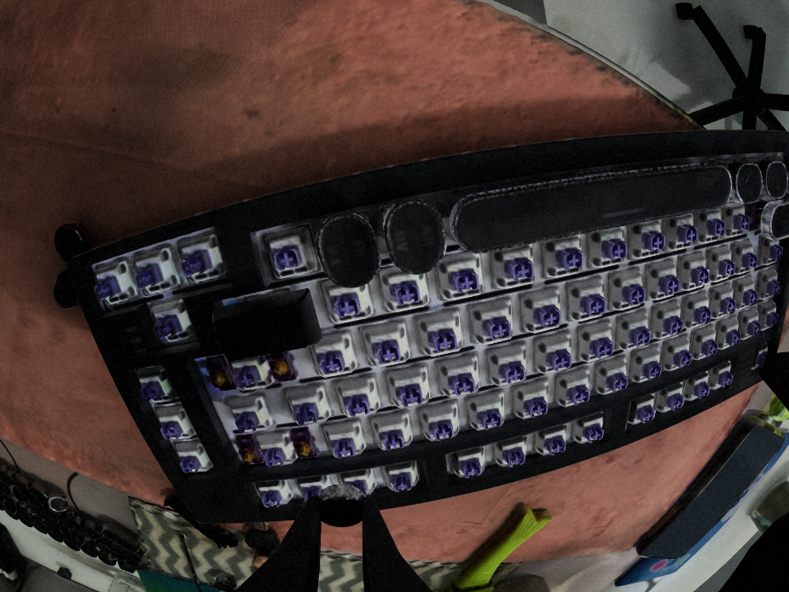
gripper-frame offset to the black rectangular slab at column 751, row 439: 12.4 inches right, then 2.5 inches down, then 2.0 inches forward.
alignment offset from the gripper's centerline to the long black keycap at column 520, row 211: 2.0 inches right, then 3.6 inches up.
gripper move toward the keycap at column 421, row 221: 0.9 inches right, then 3.5 inches up, then 0.8 inches forward.
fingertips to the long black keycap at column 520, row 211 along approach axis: 0.8 inches.
